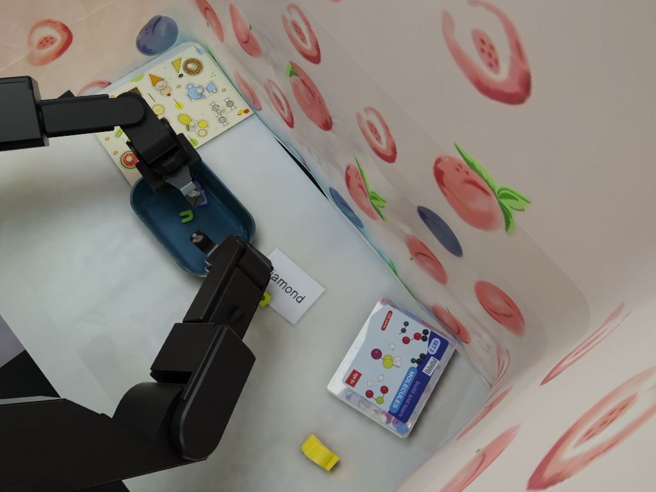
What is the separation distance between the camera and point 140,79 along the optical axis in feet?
4.475

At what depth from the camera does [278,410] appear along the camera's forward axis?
1.122m

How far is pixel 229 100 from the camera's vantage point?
134.6 cm

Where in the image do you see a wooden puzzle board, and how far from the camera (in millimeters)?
[204,109], 1338 millimeters

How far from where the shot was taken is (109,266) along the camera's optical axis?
3.991 feet

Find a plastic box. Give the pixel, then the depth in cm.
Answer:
[380, 359], 111.6 cm

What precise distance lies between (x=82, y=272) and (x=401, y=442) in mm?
665

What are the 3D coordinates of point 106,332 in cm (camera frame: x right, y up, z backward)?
(-40.5, -15.7, -117.1)

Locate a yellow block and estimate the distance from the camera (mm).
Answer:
[318, 457], 1075 mm

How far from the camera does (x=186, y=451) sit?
0.759 m

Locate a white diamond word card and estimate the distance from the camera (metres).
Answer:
[287,295], 1.196 metres

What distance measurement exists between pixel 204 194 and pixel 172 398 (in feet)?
1.864

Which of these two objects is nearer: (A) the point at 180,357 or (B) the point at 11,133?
(A) the point at 180,357

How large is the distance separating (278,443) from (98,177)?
2.075 feet

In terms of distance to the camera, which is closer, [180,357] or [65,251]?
[180,357]

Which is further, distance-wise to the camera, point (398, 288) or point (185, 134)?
point (185, 134)

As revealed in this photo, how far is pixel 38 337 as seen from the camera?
1.167 metres

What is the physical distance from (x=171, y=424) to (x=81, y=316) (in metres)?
0.500

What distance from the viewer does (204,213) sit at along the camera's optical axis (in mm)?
1254

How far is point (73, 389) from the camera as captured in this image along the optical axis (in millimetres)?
1133

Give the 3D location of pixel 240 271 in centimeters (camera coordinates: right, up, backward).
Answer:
(-12.6, -3.7, -92.6)
